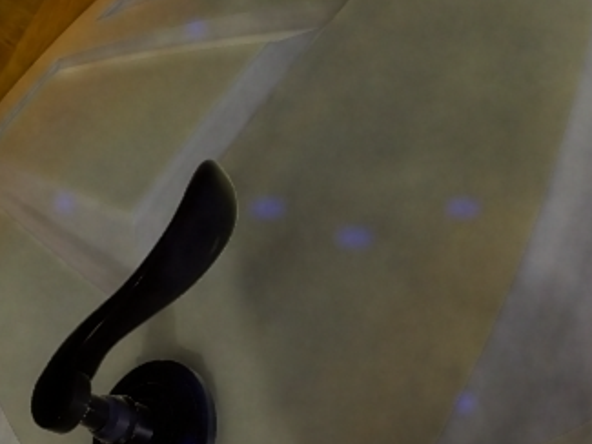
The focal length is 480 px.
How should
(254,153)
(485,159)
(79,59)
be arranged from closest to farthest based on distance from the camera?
(485,159) → (254,153) → (79,59)

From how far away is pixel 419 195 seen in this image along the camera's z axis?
0.602ft

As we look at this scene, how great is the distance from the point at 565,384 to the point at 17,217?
0.439 meters

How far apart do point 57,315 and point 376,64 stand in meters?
0.236

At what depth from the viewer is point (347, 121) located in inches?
9.15

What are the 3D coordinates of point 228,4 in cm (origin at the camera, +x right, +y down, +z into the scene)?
(-6.5, -21.1, 42.8)

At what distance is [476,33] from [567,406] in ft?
0.618

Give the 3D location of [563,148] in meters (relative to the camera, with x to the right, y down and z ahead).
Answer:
(0.103, -0.029, 0.163)

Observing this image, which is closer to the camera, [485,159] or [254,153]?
[485,159]

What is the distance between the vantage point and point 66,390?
0.136m

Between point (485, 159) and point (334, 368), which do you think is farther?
point (485, 159)

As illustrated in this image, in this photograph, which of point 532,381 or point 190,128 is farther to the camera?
point 190,128

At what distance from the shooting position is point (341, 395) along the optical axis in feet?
0.493

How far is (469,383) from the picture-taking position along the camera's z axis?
0.435 feet

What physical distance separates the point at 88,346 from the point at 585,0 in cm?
28.0

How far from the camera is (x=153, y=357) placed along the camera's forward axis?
0.201 m

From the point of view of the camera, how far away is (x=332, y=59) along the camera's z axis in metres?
0.274

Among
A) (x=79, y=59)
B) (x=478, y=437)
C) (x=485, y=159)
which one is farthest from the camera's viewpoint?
(x=79, y=59)

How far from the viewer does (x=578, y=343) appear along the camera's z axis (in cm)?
12.9

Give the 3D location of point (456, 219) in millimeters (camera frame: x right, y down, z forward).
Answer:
(59, -1, 169)

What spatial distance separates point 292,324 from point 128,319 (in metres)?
0.061

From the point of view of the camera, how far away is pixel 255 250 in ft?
0.688

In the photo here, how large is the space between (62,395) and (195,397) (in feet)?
0.172
